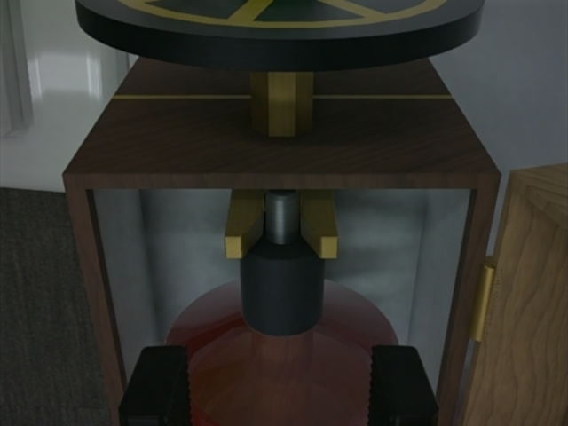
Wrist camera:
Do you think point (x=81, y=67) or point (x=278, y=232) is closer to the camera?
point (x=278, y=232)
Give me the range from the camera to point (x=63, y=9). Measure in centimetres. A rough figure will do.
69
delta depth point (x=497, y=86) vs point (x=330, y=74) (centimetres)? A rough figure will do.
9
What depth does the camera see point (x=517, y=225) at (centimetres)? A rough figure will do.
15
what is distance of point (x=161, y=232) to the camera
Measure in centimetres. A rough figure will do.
21
